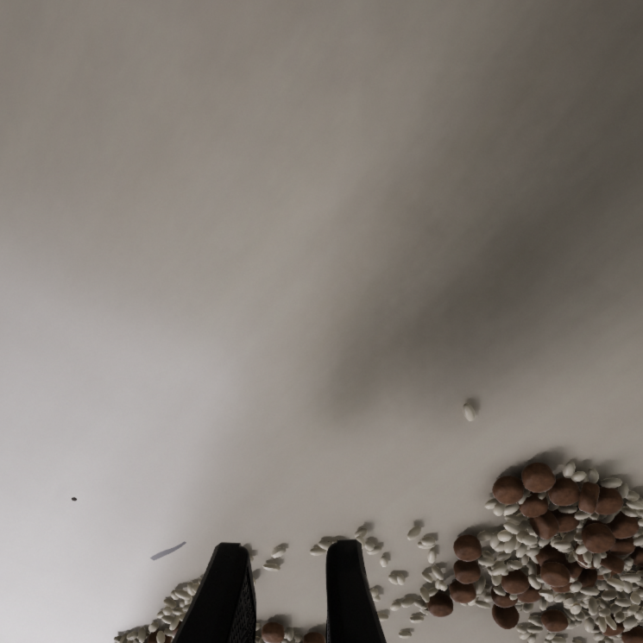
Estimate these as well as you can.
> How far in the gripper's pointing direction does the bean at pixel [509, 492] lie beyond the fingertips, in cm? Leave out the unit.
2.2
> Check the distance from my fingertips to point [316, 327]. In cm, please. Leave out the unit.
5.3
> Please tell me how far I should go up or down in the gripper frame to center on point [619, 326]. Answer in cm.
4.6 up
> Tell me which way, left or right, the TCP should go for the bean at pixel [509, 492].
right
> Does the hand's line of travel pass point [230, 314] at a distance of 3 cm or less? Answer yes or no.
No.
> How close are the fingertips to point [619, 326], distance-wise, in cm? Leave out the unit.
8.6
